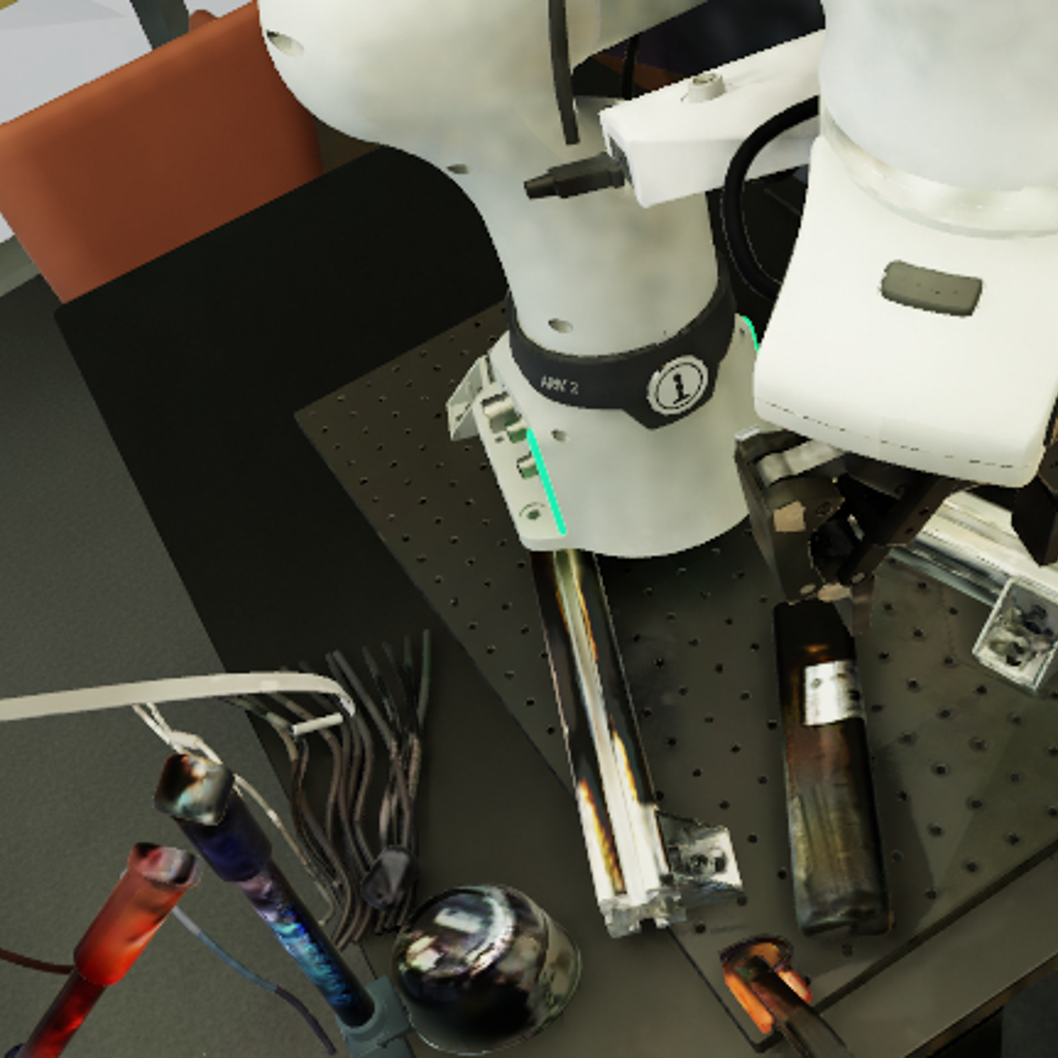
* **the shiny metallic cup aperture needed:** 8.8 centimeters
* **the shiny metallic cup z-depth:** 62.4 centimeters
